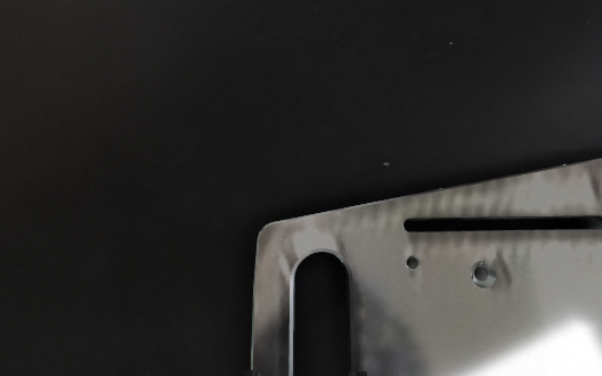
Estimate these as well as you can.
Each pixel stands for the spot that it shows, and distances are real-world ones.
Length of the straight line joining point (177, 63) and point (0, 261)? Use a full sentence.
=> The vector from point (177, 63) to point (0, 261) has a length of 5.1 inches.
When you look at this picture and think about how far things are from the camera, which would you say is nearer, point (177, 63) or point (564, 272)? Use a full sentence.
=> Of point (564, 272) and point (177, 63), the one nearer the lens is point (564, 272).
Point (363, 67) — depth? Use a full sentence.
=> From where the picture was taken, point (363, 67) is about 9.4 inches away.
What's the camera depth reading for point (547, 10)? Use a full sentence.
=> The camera is separated from point (547, 10) by 9.5 inches.
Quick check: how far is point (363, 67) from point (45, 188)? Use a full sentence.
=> The direct distance between point (363, 67) and point (45, 188) works out to 7.0 inches.
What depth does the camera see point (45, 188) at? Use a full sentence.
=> Relative to the camera, point (45, 188) sits at a depth of 9.3 inches.
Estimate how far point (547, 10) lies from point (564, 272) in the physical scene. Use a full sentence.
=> The 3D distance between point (564, 272) and point (547, 10) comes to 5.8 inches.
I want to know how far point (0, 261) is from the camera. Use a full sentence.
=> From where the picture was taken, point (0, 261) is about 9.1 inches away.
